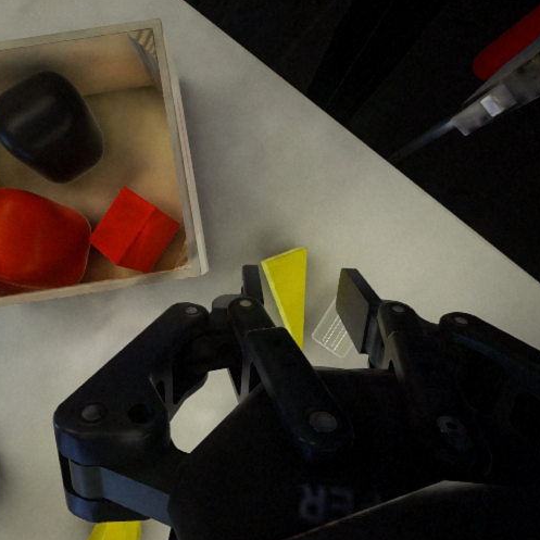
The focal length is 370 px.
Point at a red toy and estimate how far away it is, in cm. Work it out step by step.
Pixel: (28, 223)
Opposite edges: (22, 286), (39, 195)
Apparent size = √((39 − 22)² + (286 − 195)²) = 93 px
True size ≈ 5.1 cm
Depth = focal length × true size ÷ apparent size = 370 × 5.1 ÷ 93 = 20.3 cm
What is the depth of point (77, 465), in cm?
7.6
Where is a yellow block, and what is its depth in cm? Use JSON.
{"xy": [287, 276], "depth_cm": 21.7}
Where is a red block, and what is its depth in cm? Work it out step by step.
Pixel: (122, 242)
Opposite edges: (114, 263), (153, 204)
Apparent size = √((153 − 114)² + (263 − 204)²) = 71 px
True size ≈ 3.9 cm
Depth = focal length × true size ÷ apparent size = 370 × 3.9 ÷ 71 = 20.3 cm
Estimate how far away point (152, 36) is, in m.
0.19
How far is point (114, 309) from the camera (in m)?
0.25
